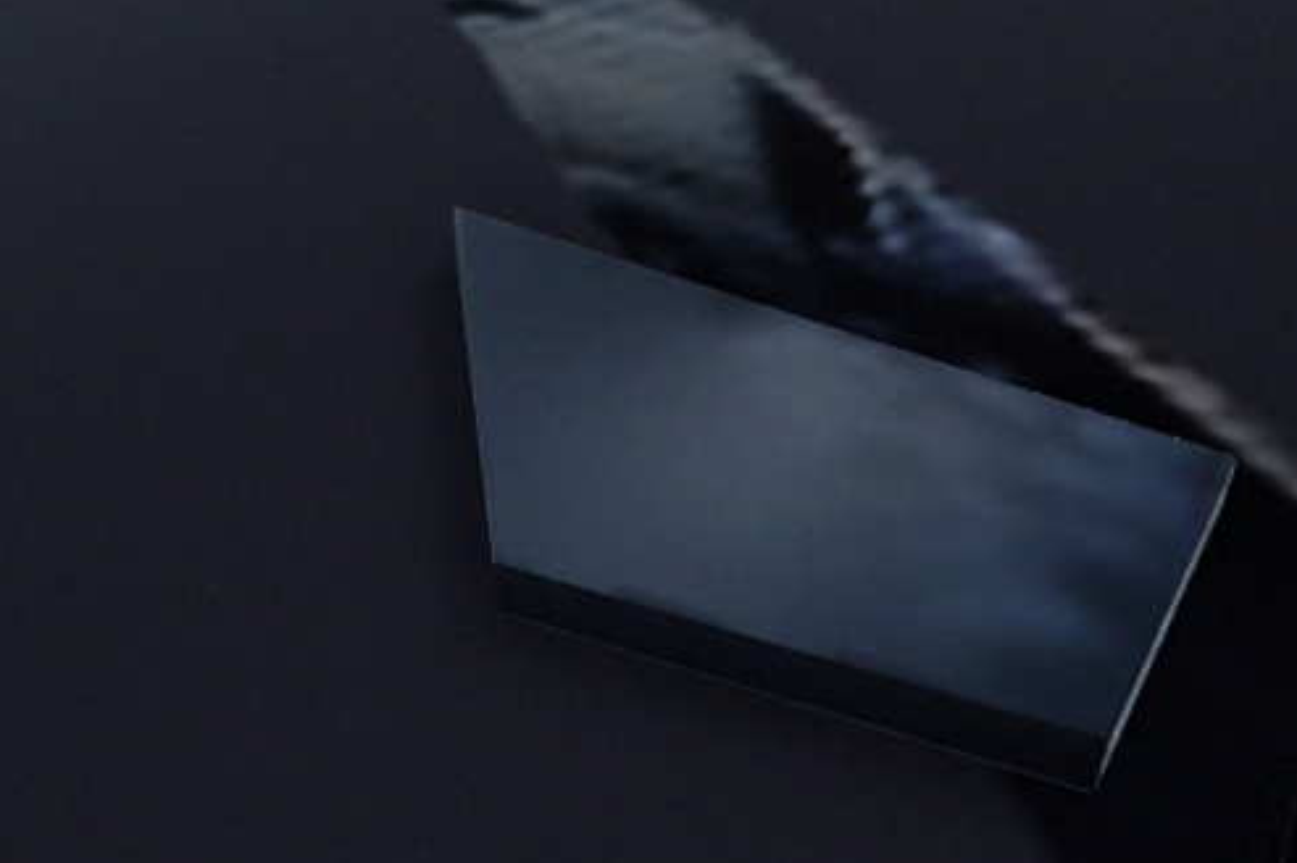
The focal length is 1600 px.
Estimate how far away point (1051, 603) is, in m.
0.117
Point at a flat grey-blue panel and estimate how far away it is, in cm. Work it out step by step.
Location: (790, 561)
Edges: (476, 409), (1164, 629)
Size in the image = sqrt((1164 - 476)**2 + (629 - 409)**2) = 722 px
Real size ~ 5.6 cm
Distance from the camera = focal length * real size / size in the image = 1600 * 5.6 / 722 = 12.4 cm
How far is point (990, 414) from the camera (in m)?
0.131
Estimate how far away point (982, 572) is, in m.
0.120
